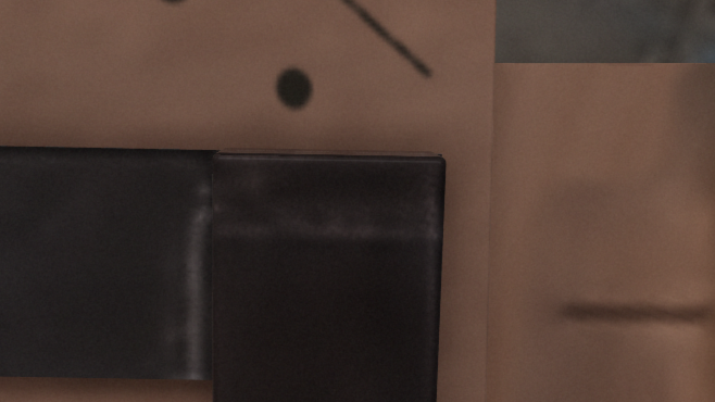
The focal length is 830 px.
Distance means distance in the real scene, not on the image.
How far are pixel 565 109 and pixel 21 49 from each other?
0.107m

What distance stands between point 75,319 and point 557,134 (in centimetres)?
10.4

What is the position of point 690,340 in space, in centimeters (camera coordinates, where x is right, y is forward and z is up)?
(7.1, 18.0, -3.0)

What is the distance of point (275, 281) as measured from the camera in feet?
0.399

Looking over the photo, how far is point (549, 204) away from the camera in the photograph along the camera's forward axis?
0.584 feet

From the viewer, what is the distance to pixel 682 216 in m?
0.176

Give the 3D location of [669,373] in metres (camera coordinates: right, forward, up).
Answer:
(0.067, 0.181, -0.037)

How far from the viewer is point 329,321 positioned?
0.123 m

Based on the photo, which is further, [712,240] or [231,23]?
[712,240]

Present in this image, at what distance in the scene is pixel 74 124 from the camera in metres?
0.140

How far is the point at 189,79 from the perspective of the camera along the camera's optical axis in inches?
5.48

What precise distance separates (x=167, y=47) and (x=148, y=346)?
5.0 centimetres

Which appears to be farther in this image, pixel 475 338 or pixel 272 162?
pixel 475 338

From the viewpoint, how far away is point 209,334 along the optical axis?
128 mm

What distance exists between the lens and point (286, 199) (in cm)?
12.0

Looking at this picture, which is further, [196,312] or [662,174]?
[662,174]

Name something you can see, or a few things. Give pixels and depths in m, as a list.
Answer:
- dark grey try square (317, 321): 0.123 m
